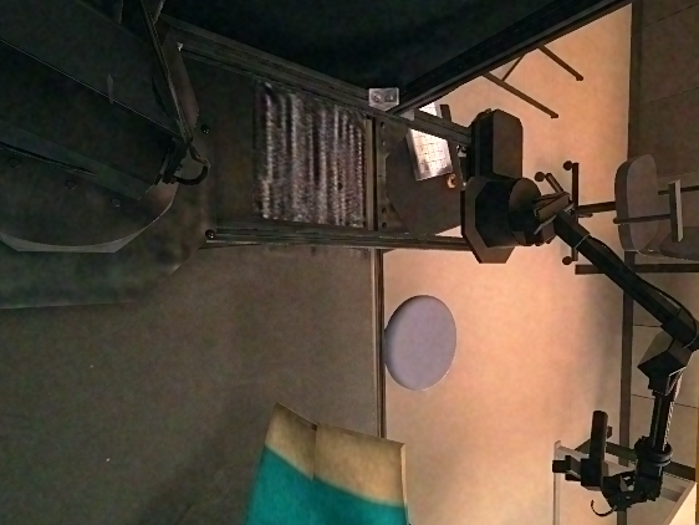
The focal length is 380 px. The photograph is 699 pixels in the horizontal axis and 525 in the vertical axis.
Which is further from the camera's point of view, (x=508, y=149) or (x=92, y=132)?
(x=508, y=149)

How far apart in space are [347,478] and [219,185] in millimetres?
320

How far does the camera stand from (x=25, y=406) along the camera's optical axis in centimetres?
31.2

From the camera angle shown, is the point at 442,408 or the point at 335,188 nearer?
the point at 335,188

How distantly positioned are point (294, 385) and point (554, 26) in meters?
0.418

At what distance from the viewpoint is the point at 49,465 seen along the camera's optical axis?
1.038 feet

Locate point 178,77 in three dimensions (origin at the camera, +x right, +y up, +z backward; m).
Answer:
(-0.078, 0.085, -0.201)

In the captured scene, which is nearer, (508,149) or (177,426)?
(177,426)

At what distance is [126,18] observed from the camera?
18.0 centimetres

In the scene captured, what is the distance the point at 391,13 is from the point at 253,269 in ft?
0.934

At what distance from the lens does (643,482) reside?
0.513 meters

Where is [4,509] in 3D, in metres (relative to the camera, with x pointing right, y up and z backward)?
(-0.252, -0.185, -0.302)

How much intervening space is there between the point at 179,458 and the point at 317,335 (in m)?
0.177

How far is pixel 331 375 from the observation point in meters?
0.456

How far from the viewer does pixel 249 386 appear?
1.320 feet

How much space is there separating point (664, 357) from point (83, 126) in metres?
0.588

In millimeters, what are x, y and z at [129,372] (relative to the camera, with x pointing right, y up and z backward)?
(-185, -98, -349)

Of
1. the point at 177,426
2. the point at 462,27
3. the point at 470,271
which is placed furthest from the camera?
the point at 470,271

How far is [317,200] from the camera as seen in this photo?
45.7 cm

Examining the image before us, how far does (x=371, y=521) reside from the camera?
0.453ft

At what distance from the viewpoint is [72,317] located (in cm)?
33.1

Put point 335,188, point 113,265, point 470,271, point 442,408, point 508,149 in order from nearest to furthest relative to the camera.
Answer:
point 113,265, point 335,188, point 508,149, point 442,408, point 470,271

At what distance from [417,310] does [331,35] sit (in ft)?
2.079
